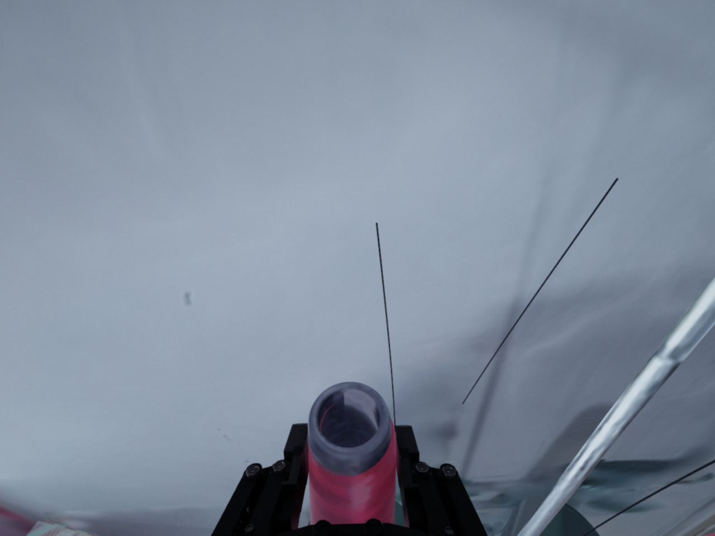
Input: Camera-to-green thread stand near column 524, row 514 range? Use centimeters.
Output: 25.5 cm
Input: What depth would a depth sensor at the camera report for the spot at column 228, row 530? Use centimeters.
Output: 10.3 cm
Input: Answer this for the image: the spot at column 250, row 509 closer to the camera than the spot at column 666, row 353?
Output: no
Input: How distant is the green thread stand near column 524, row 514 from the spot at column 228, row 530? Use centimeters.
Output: 25.5 cm
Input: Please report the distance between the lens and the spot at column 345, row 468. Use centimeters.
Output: 11.5 cm
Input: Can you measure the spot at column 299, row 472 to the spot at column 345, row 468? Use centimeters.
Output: 2.2 cm
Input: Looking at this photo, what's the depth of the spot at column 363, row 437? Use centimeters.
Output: 15.7 cm
